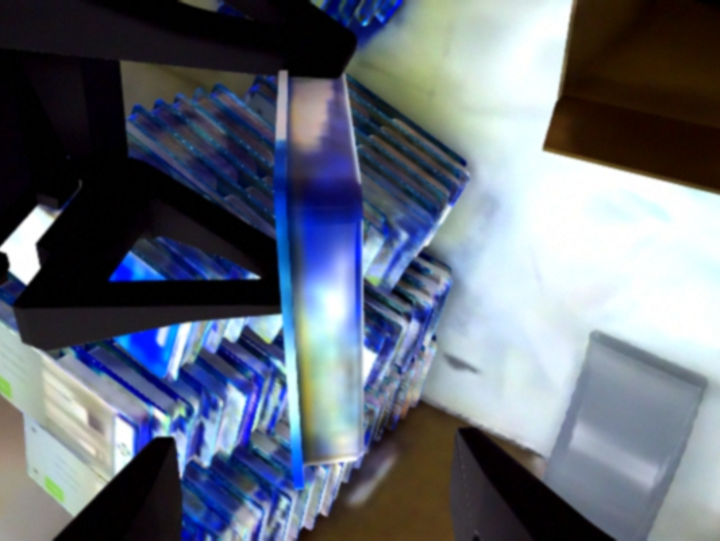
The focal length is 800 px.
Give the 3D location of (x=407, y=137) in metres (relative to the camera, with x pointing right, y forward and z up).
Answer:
(0.031, 0.532, 0.088)

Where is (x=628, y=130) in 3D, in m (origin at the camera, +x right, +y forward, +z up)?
(0.093, 0.281, 0.048)

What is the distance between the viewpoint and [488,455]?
0.334ft

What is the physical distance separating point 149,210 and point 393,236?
26.8 cm

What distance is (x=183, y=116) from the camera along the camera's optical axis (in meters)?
0.476

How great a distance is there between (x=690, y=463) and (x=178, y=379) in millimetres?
354

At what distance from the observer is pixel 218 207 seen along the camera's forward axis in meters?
0.239

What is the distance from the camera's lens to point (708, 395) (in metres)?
0.529

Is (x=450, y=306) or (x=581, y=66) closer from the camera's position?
(x=581, y=66)

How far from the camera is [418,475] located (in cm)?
60.6

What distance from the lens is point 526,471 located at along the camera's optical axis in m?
0.097

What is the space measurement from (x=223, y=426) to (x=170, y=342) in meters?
0.093

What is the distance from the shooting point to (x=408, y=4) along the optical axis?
50.8 centimetres

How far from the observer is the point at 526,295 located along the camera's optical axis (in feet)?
1.858

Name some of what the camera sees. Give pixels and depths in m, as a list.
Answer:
- blue white pack [215,411]: 0.461 m
- flat rectangular pack [310,141]: 0.140 m

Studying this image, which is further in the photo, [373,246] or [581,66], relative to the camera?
[373,246]

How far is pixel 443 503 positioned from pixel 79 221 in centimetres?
42.6

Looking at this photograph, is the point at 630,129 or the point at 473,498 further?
the point at 630,129
